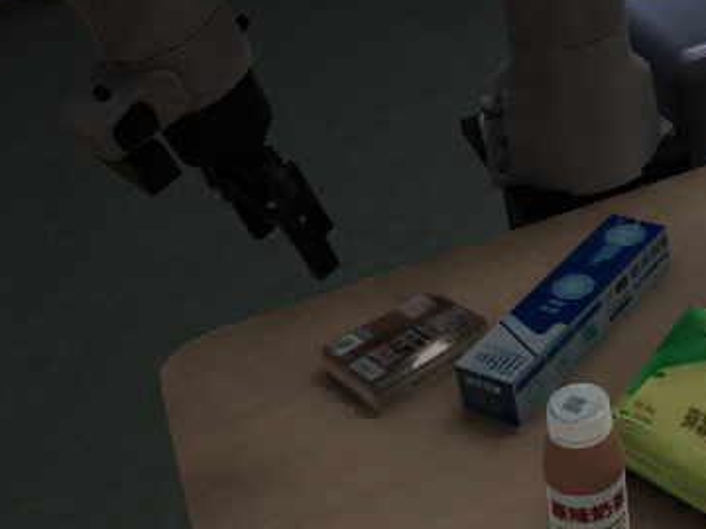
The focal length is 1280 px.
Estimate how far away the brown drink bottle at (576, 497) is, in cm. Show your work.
True size ≈ 5.2 cm
Edge pixels: (544, 501), (627, 493)
Size in pixels = √((627 − 544)² + (501 − 493)²) = 83 px
Depth = focal length × true size ÷ size in pixels = 1280 × 5.2 ÷ 83 = 80.2 cm
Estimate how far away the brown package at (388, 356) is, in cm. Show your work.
True size ≈ 11.8 cm
Edge pixels: (344, 384), (466, 308)
Size in pixels = √((466 − 344)² + (384 − 308)²) = 144 px
Depth = focal length × true size ÷ size in pixels = 1280 × 11.8 ÷ 144 = 104.9 cm
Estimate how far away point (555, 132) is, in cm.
117.1
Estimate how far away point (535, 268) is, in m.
1.126
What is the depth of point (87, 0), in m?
0.777
